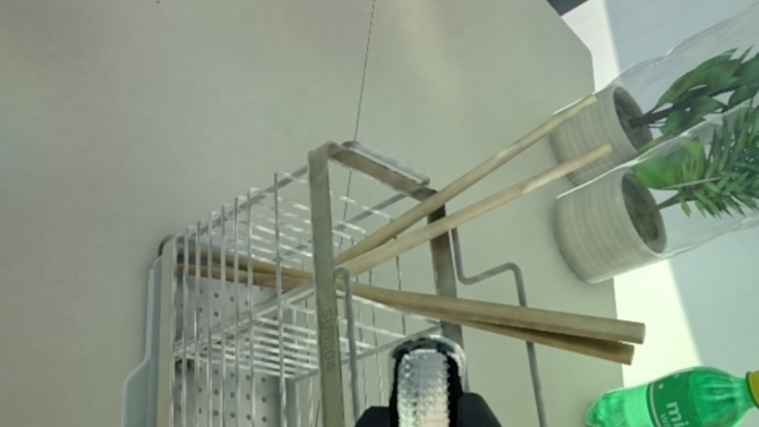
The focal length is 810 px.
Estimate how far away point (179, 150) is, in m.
0.486
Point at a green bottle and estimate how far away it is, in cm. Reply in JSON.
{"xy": [645, 413], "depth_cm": 69.6}
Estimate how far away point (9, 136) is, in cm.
40.4
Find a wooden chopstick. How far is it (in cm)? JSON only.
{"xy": [435, 199], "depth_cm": 40.0}
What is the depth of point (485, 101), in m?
0.819
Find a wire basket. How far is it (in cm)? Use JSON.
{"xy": [205, 425], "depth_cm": 40.4}
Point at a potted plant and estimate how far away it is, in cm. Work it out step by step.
Position in the image: (751, 161)
Edge pixels: (688, 129), (732, 232)
Apparent span = √((732 − 688)² + (232 − 129)²) = 112 px
Real span ≈ 10.5 cm
Distance = focal length × real span / apparent span = 810 × 10.5 / 112 = 75.9 cm
